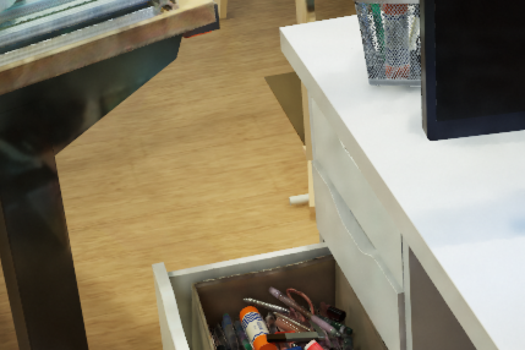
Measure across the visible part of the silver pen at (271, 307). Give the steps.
Physical size ≈ 6.4 cm
Opposite edges: (243, 299), (289, 312)
Size in the image = √((289 − 243)² + (312 − 299)²) = 48 px
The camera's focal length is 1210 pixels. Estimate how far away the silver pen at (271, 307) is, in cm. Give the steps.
Depth = focal length × physical size ÷ size in the image = 1210 × 6.4 ÷ 48 = 161.3 cm
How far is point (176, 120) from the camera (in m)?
3.057
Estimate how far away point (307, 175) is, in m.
2.728
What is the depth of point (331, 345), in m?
1.521
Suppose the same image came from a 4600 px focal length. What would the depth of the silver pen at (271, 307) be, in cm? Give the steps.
Depth = focal length × physical size ÷ size in the image = 4600 × 6.4 ÷ 48 = 613.3 cm
